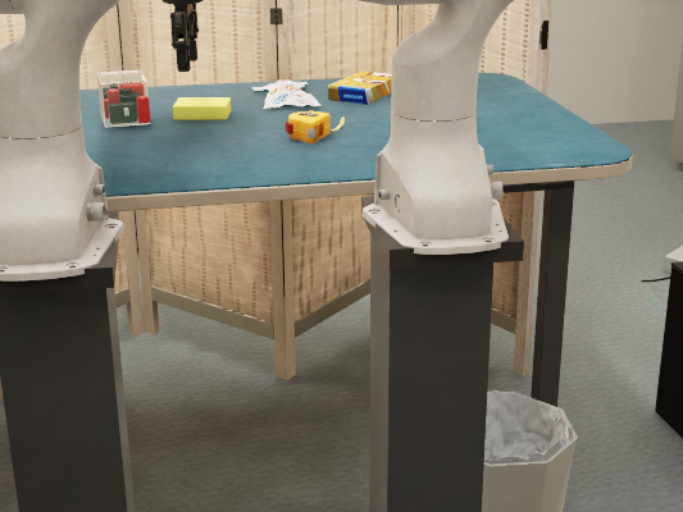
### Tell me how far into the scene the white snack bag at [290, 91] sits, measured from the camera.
Roughly 2.08 meters from the viewpoint.

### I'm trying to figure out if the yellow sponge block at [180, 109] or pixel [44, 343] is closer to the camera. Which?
Should be pixel [44, 343].

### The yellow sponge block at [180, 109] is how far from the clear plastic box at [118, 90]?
My estimate is 0.12 meters.

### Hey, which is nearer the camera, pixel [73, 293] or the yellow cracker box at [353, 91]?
pixel [73, 293]

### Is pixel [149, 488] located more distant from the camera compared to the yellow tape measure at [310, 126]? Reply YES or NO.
YES

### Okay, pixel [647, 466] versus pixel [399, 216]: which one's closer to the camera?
It's pixel [399, 216].

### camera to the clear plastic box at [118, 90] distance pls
Somewhere near 1.93 meters.

